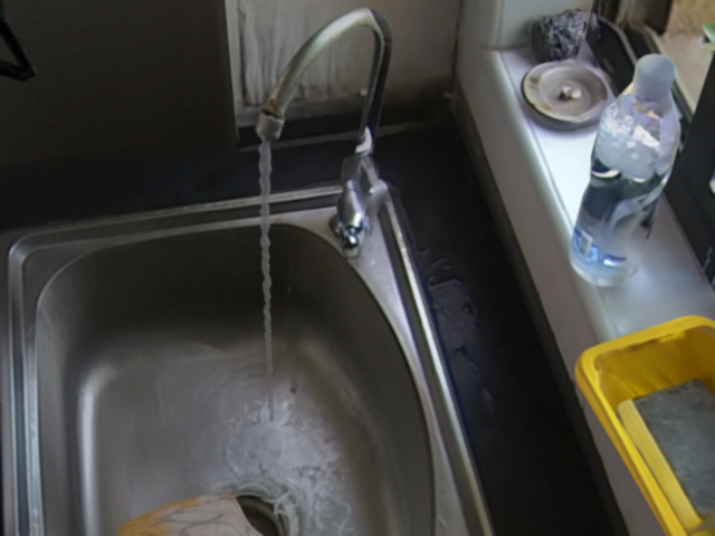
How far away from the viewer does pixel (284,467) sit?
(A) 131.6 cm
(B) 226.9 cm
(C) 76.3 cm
(A)
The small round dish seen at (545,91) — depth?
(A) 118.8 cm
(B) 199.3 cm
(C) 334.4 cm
(A)
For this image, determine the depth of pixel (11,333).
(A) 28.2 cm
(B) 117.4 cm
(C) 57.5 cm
(B)
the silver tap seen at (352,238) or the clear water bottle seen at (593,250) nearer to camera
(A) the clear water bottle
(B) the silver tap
(A)
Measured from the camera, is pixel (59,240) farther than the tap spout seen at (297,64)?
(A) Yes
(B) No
(A)
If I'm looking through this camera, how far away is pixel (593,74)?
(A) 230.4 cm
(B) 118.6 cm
(B)
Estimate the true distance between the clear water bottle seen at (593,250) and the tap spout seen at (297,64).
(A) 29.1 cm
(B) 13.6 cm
(A)
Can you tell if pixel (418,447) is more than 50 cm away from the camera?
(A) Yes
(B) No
(A)
